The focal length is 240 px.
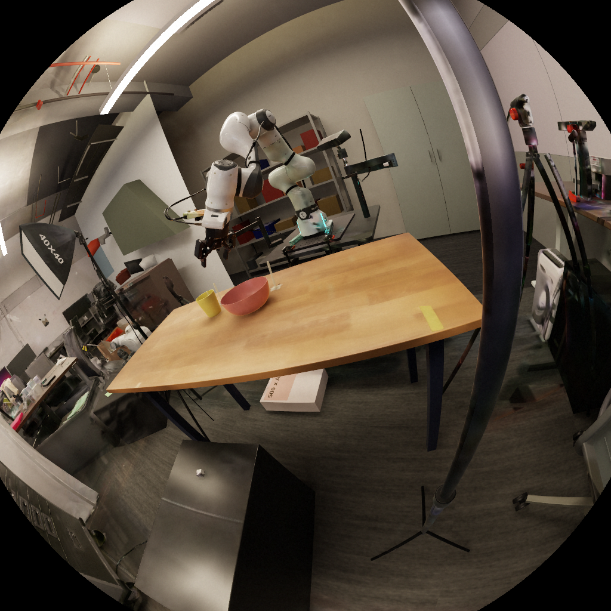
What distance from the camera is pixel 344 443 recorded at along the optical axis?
0.998 metres

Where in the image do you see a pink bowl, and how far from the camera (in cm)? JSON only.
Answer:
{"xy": [237, 299], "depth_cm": 82.5}

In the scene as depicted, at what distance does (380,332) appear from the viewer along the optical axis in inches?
17.61

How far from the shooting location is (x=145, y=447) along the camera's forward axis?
1.312 m

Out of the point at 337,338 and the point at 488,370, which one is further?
the point at 337,338

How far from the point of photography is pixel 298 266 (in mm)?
968

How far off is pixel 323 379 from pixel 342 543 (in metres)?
0.888

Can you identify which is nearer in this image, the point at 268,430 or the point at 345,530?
the point at 345,530

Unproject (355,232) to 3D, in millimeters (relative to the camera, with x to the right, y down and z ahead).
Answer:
(234, -340, 1072)

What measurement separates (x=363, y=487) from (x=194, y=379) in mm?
800

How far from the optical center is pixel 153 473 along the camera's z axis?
109.2 centimetres

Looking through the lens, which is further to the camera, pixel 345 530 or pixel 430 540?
pixel 345 530

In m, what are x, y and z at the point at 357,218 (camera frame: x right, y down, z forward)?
(0.297, -0.497, 1.292)

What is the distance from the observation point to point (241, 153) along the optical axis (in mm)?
727

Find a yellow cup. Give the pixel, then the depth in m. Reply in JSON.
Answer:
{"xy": [212, 304], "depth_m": 0.818}

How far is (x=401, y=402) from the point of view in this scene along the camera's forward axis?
107.2 cm

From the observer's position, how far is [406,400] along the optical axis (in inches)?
42.01

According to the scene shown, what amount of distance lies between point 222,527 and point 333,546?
0.520 metres

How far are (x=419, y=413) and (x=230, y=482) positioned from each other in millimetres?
874
